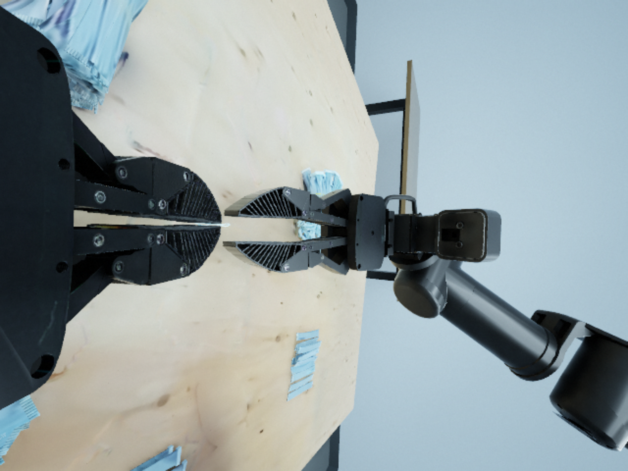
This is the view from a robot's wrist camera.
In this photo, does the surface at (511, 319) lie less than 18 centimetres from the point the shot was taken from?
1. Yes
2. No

2

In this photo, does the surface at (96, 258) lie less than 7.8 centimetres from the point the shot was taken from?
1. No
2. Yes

1

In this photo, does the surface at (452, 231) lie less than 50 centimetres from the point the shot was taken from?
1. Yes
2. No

1

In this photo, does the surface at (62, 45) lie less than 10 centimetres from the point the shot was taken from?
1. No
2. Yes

1

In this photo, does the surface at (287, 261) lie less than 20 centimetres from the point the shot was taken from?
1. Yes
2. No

2

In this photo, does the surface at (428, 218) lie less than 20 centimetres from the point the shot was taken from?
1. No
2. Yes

1

